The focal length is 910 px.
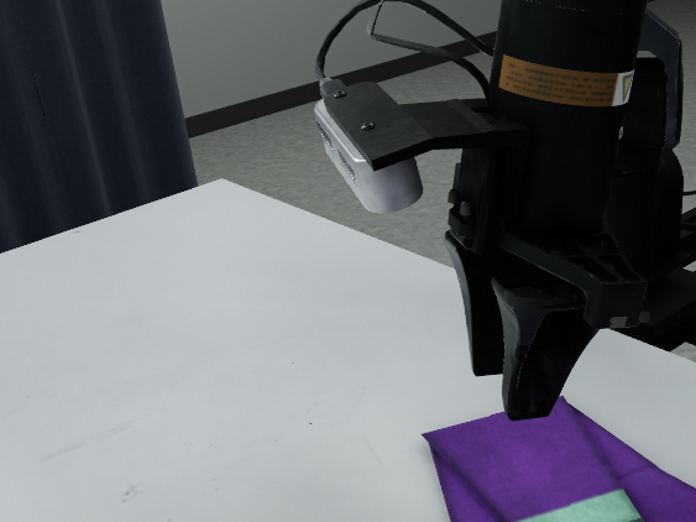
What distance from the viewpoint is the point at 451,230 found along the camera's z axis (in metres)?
0.390

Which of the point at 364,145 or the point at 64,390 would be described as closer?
the point at 364,145

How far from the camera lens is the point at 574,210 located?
36.2cm

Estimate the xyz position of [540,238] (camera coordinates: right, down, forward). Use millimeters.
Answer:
(78, -9, 365)

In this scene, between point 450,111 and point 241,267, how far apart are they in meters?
0.411

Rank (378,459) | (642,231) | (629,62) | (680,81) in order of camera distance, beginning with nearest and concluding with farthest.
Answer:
(629,62), (378,459), (680,81), (642,231)

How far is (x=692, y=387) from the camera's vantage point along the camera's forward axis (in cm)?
52.4

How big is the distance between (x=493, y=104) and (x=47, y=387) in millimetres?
385

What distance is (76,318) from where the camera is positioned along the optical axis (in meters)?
0.704

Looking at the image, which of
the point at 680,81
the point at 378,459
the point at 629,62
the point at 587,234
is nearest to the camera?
the point at 629,62

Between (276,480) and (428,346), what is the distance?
0.501 ft

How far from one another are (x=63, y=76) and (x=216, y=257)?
656 mm

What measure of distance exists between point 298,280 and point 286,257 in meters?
0.046

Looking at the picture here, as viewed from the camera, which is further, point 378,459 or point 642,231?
point 642,231

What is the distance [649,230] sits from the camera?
1.967 feet

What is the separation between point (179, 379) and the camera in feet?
1.992

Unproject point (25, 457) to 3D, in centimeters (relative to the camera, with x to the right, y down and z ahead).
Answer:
(-18.5, 11.3, 55.0)

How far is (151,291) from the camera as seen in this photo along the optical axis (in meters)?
0.731

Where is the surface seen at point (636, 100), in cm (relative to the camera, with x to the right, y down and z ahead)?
(17.9, -10.0, 55.2)

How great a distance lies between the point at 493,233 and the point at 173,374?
31.1cm

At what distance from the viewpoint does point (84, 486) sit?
51.7 cm

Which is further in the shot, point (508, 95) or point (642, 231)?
point (642, 231)

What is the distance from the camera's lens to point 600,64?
33.8 cm
